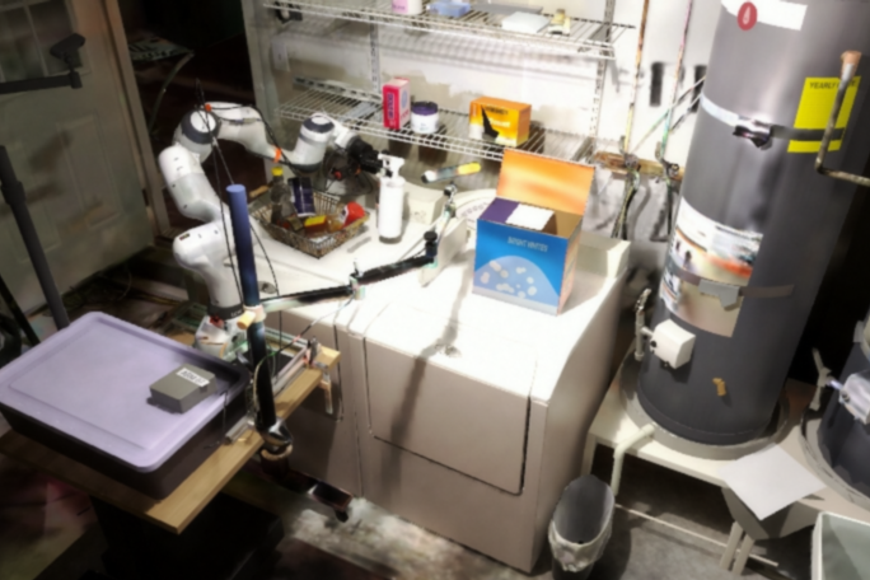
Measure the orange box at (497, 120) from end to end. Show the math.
True size ≈ 20.1 cm
Opposite edges: (469, 116), (528, 126)
Apparent size = √((528 − 469)² + (126 − 116)²) = 60 px
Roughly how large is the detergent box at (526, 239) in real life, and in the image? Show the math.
True size ≈ 45.9 cm
Opposite edges: (513, 305), (545, 155)
Apparent size = √((545 − 513)² + (305 − 155)²) = 153 px
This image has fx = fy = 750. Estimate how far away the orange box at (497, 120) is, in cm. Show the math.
Depth = focal length × true size / apparent size = 750 × 20.1 / 60 = 251.3 cm
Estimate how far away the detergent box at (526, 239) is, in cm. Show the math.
Depth = focal length × true size / apparent size = 750 × 45.9 / 153 = 225.0 cm
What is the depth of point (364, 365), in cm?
238.3
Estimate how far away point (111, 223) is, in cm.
365.8
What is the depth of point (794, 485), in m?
2.377
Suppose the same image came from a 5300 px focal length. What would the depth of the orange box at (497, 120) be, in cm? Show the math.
Depth = focal length × true size / apparent size = 5300 × 20.1 / 60 = 1775.5 cm
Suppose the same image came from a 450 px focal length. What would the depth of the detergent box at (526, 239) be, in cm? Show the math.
Depth = focal length × true size / apparent size = 450 × 45.9 / 153 = 135.0 cm
